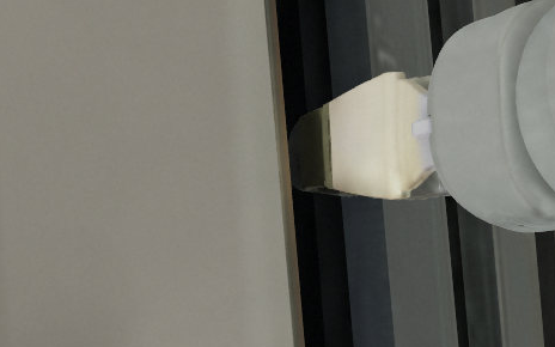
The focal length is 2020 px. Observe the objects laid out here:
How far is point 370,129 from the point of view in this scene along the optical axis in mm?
738

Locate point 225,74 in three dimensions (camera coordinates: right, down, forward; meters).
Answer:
(-0.019, -0.036, 0.745)

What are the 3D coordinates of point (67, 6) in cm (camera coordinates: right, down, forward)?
(-7.9, -6.3, 76.4)

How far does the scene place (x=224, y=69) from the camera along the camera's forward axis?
2.445 ft

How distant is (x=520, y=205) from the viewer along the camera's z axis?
0.665 meters

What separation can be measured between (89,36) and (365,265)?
0.159m

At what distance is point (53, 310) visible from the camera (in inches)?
29.85

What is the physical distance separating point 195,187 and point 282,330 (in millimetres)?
62

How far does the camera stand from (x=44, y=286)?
760mm

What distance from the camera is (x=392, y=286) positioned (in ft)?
2.755

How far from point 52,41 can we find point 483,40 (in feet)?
0.585

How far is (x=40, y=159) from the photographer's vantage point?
764mm

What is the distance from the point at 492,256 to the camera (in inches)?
41.74

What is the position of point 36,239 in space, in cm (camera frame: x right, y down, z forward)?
(-9.0, 2.5, 76.2)

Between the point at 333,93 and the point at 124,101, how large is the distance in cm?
12.2

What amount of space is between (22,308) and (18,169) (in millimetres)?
52

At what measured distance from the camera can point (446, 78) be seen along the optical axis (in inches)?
27.07
